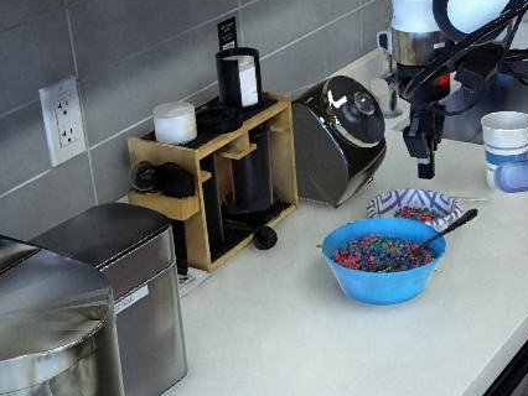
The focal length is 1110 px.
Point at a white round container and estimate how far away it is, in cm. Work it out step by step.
Location: (175, 120)
Edges: (172, 102), (177, 144)
Span in the image = √((177 − 172)² + (144 − 102)²) = 42 px
Actual span ≈ 6.5 cm
Depth = focal length × actual span / span in the image = 1110 × 6.5 / 42 = 171.8 cm
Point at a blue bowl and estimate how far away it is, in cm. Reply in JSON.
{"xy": [352, 285], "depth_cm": 153.9}
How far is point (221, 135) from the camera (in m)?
1.646
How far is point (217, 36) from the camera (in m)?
1.797
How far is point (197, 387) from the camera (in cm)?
140.5
